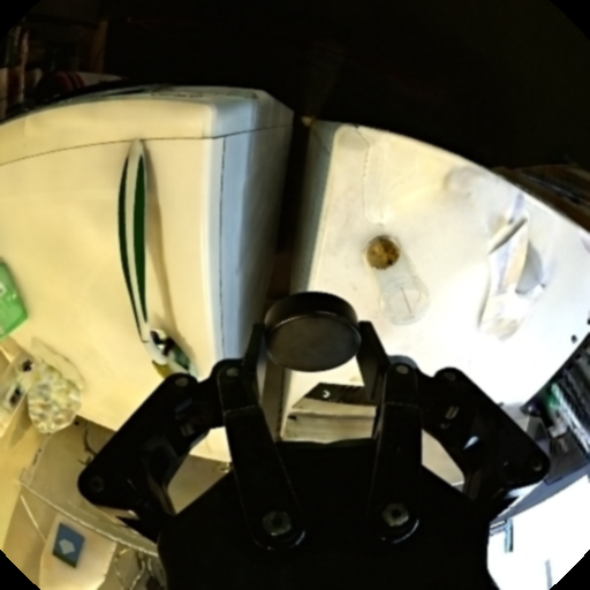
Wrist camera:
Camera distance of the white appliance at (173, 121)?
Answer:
15.0 centimeters.
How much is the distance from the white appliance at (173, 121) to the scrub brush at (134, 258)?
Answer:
10.7 centimeters.
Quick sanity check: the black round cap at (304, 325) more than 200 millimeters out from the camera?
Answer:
Nope.
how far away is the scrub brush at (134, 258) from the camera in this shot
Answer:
18.0 centimeters.
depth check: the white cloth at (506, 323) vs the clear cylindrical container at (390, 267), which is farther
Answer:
The white cloth.
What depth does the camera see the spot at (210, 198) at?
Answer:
19.2 centimeters.
